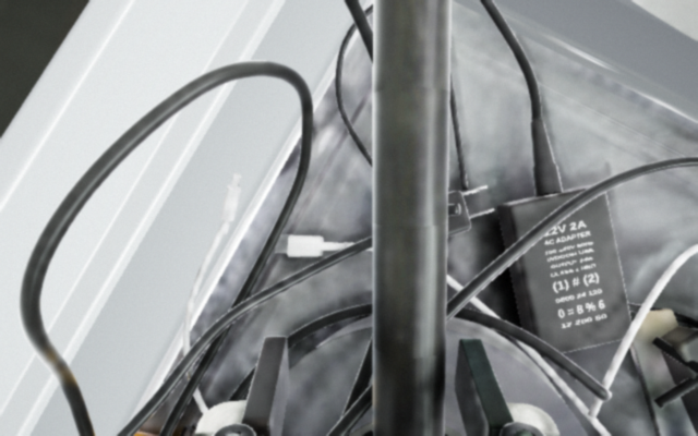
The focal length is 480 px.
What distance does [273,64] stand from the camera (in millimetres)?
170

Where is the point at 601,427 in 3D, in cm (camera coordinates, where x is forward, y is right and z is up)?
(23.1, 12.3, -10.2)

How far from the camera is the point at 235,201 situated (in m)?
0.229

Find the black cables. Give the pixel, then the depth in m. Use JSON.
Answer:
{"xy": [586, 305], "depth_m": 0.240}

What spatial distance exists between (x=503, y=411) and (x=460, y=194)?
0.133 metres

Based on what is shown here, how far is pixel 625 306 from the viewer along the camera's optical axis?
24.0 centimetres

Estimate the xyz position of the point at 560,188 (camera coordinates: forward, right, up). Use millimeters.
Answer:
(243, 108, 15)

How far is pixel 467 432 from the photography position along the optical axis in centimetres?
14.3

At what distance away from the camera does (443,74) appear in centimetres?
14.4

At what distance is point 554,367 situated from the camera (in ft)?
0.883

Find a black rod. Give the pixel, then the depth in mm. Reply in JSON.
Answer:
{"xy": [399, 348], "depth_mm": 150}

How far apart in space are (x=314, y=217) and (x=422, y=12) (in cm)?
15.3

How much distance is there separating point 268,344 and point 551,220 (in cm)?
12.7

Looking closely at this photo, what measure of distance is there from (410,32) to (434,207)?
5.2 cm

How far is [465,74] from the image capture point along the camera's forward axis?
0.287m

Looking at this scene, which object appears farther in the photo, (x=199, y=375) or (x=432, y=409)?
(x=199, y=375)

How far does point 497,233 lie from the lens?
27.7 centimetres

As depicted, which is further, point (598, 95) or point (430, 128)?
point (598, 95)

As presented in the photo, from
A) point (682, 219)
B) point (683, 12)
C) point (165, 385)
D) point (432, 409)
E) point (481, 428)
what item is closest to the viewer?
point (481, 428)
